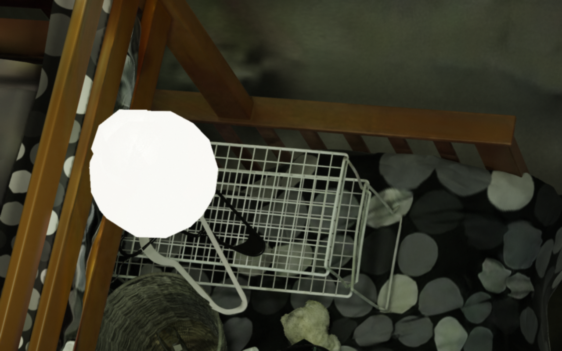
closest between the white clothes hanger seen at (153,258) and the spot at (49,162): The spot at (49,162).
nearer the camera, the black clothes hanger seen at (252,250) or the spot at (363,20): The black clothes hanger seen at (252,250).
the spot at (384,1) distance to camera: 5.56 metres.
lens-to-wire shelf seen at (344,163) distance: 4.12 metres.
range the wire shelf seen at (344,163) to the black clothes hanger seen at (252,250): 0.25 metres.
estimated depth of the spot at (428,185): 4.44 metres.
